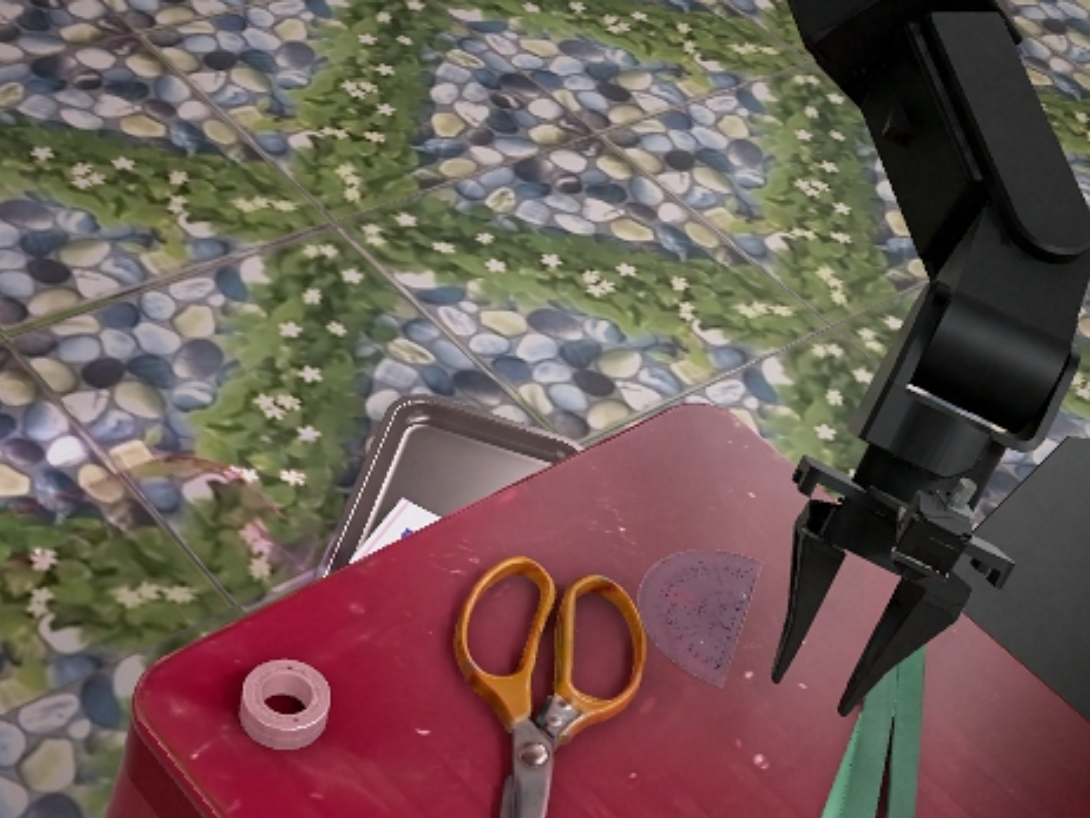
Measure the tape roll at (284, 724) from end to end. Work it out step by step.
True size ≈ 4.4 cm
Endpoints: (285, 660), (285, 749)
Size in the image = 749 - 660 = 89 px
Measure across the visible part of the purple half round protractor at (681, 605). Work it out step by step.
True size ≈ 5.8 cm
Endpoints: (639, 592), (742, 625)
Size in the image = √((742 - 639)² + (625 - 592)²) = 108 px
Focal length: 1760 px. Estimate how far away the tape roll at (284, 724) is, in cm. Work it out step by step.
Depth = focal length × true size / size in the image = 1760 × 4.4 / 89 = 87.0 cm
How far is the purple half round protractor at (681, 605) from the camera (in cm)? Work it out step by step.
Depth = focal length × true size / size in the image = 1760 × 5.8 / 108 = 94.5 cm
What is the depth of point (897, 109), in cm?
86.9
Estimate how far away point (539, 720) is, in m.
0.861
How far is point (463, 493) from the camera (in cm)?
166.6
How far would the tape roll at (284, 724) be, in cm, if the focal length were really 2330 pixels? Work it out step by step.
Depth = focal length × true size / size in the image = 2330 × 4.4 / 89 = 115.2 cm
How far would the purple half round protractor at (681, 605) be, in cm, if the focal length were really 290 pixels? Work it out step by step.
Depth = focal length × true size / size in the image = 290 × 5.8 / 108 = 15.6 cm
